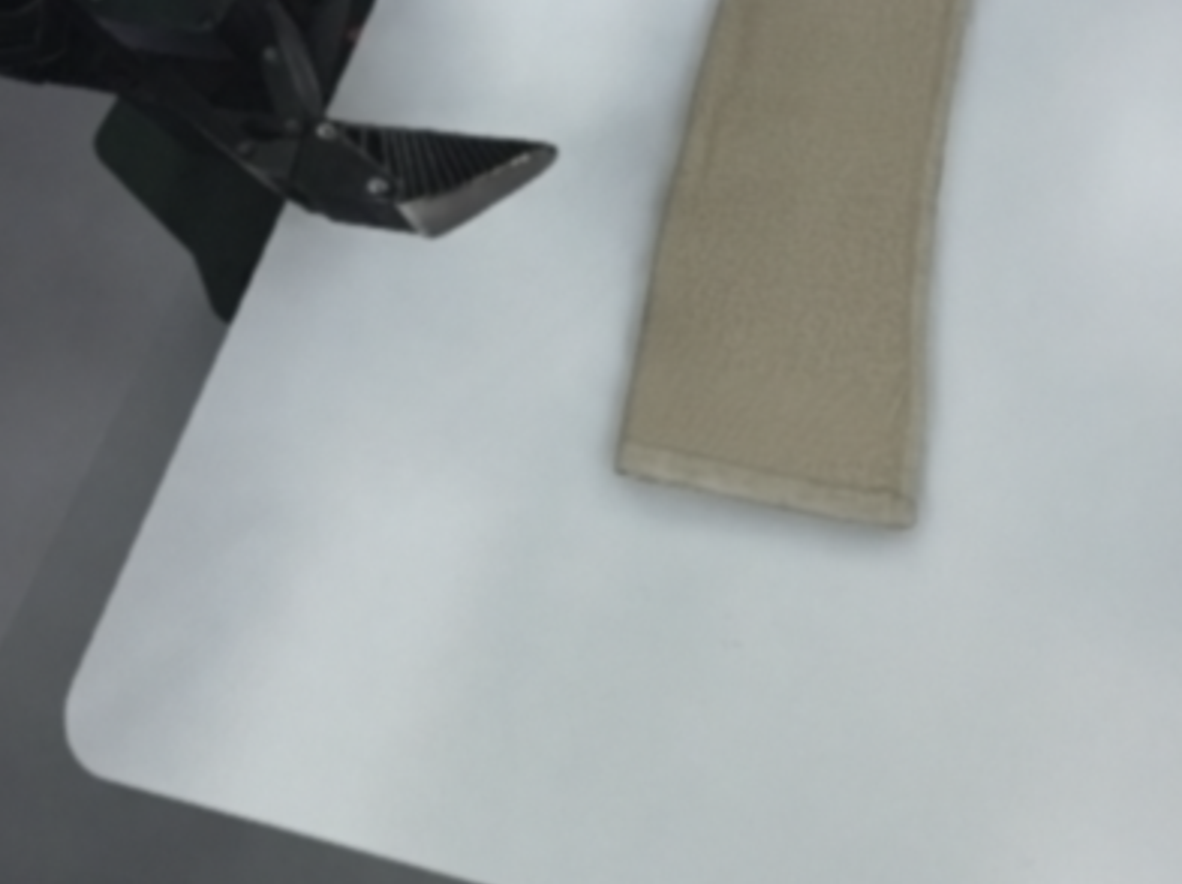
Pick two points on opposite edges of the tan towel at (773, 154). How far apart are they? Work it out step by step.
Physical size ≈ 16.2 cm
Edges: (683, 143), (941, 175)
Size in the image = √((941 − 683)² + (175 − 143)²) = 260 px
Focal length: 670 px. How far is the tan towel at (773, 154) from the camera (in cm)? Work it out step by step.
Distance from the camera = focal length × physical size / size in the image = 670 × 16.2 / 260 = 41.7 cm
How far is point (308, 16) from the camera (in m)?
0.25
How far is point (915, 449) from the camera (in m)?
0.37
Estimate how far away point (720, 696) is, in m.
0.35
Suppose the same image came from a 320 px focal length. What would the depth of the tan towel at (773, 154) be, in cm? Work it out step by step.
Distance from the camera = focal length × physical size / size in the image = 320 × 16.2 / 260 = 19.9 cm
